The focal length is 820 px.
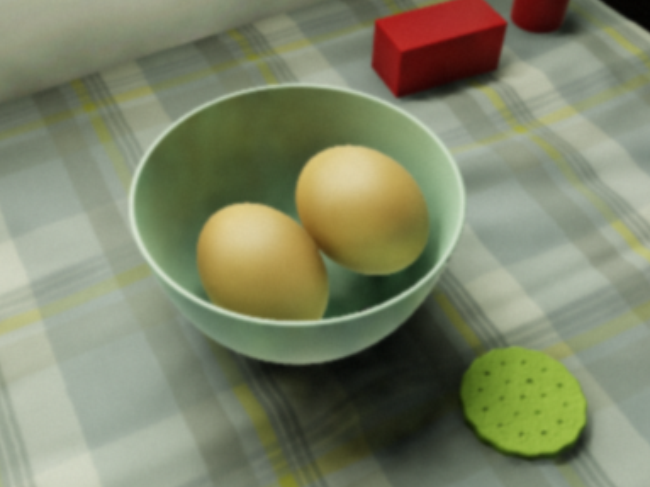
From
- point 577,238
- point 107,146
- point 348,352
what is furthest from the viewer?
point 107,146

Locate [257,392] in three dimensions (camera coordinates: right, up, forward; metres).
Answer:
(-0.025, -0.054, 0.295)

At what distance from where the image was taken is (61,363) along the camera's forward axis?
306 millimetres

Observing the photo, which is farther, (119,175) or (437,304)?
(119,175)

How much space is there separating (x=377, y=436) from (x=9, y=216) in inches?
7.38

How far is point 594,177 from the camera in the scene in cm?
37.8

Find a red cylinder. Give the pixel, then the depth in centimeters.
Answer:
[550, 7], 43.7 centimeters

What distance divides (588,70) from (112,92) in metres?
0.243

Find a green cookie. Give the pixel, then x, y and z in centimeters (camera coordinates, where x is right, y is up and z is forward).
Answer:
[504, 387], at (6.5, -5.2, 29.7)

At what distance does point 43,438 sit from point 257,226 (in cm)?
10.7

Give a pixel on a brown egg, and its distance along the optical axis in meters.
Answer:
(387,223), 0.285 meters

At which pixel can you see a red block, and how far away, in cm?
(450, 56), 40.6 cm

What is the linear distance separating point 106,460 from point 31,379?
4.8cm

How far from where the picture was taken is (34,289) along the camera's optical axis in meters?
0.327

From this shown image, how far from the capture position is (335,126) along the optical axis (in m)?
0.334

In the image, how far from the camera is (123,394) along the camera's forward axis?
297mm

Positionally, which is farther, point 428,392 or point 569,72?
point 569,72

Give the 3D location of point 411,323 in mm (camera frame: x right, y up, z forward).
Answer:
(33, -30, 313)

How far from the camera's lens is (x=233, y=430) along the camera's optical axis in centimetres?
28.1

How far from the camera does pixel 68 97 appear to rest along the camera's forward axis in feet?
1.337

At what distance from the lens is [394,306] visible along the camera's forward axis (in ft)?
0.844
